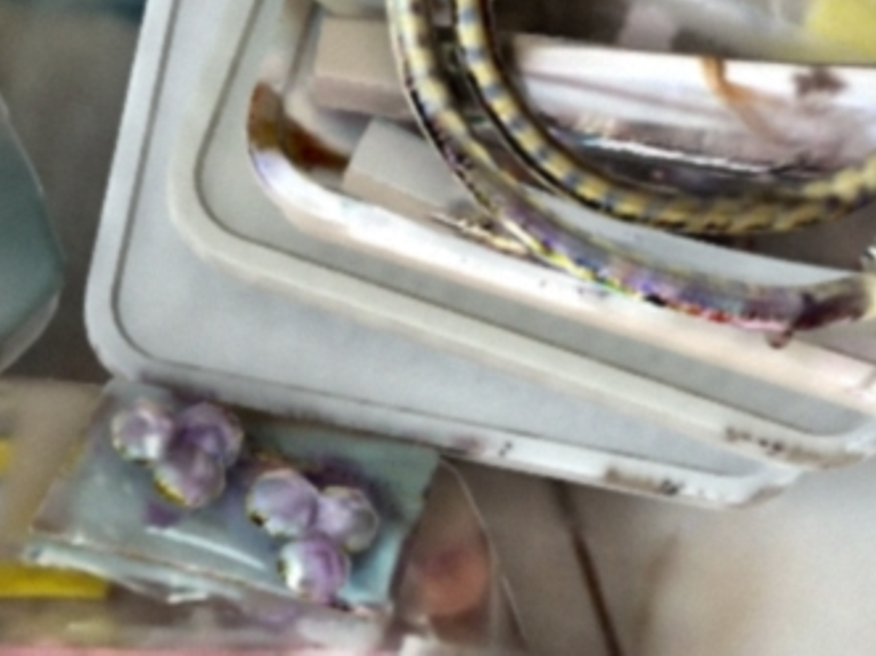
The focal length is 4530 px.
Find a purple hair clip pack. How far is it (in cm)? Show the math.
Location: (271, 472)
Endpoints: (71, 451), (415, 536)
Apparent span = √((415 − 71)² + (536 − 451)²) = 354 px
Actual span ≈ 8.4 cm
Depth = focal length × actual span ÷ apparent span = 4530 × 8.4 ÷ 354 = 107.5 cm
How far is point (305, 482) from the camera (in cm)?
105.9
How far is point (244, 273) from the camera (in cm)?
104.7
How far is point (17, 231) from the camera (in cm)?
107.8
